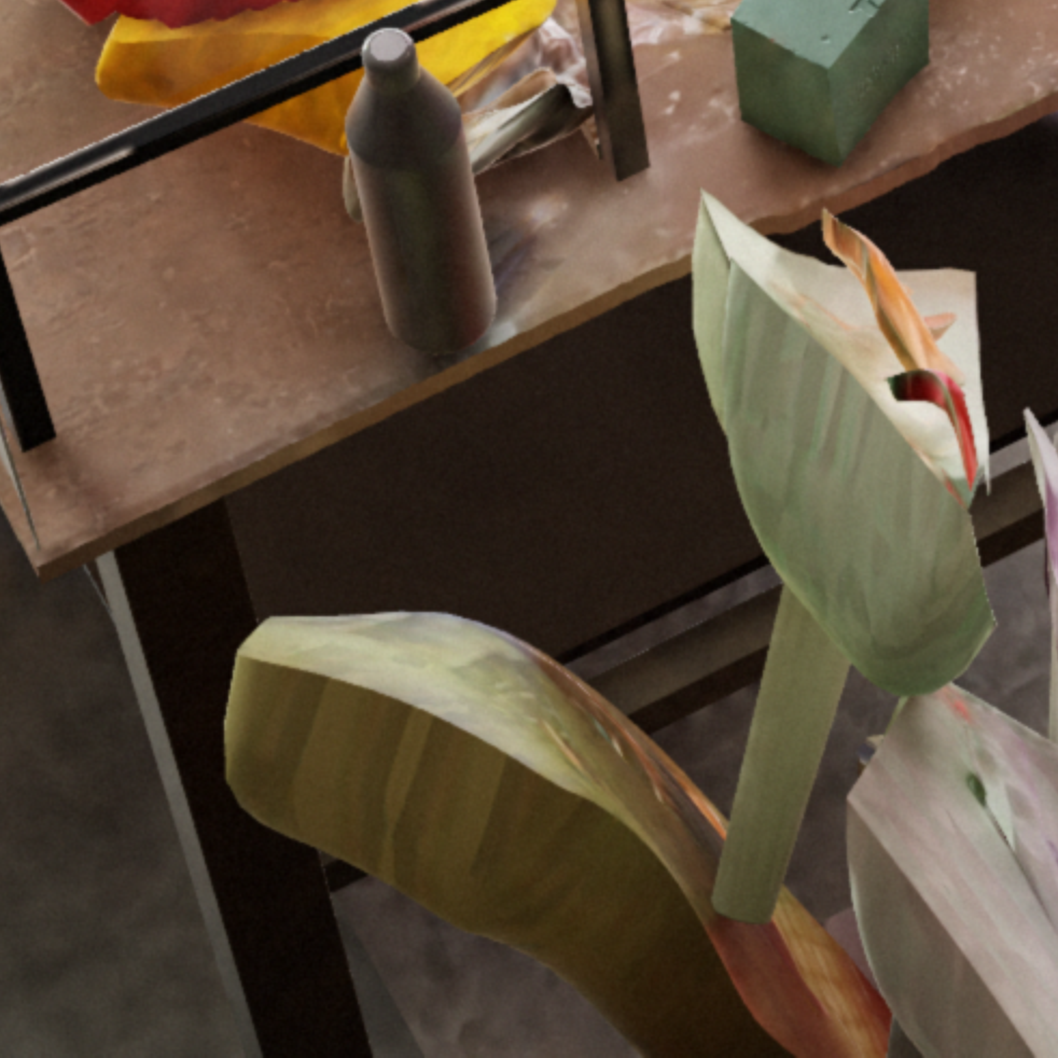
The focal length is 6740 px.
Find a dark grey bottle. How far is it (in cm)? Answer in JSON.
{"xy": [397, 119], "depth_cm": 272.5}
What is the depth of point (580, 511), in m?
3.339
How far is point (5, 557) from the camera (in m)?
3.647
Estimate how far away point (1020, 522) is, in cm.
334.2
